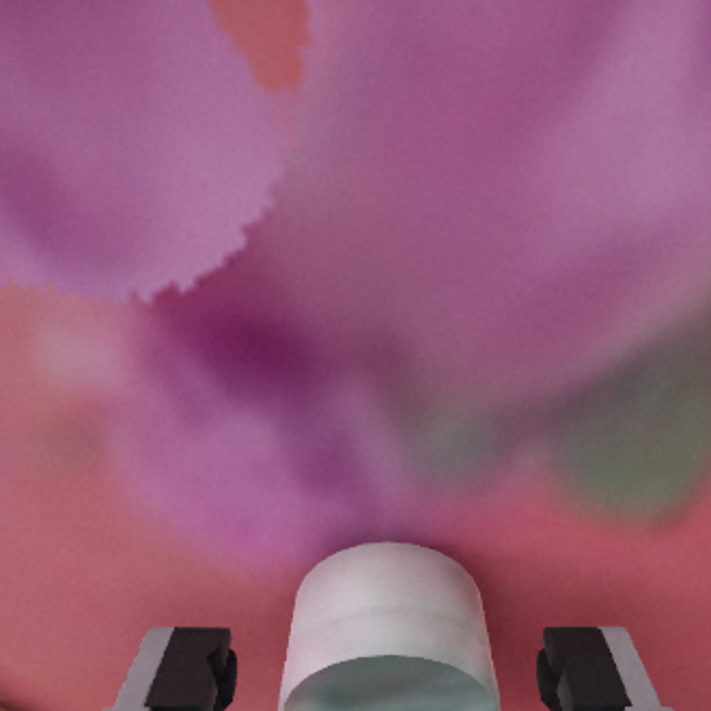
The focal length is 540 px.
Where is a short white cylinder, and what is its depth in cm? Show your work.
Position in the image: (406, 636)
Edges: (287, 658), (490, 658)
Apparent size = 490 − 287 = 203 px
Actual size ≈ 3.6 cm
Depth = focal length × actual size / apparent size = 540 × 3.6 / 203 = 9.6 cm
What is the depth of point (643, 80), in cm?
6.8
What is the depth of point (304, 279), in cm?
8.1
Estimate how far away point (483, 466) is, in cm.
10.0
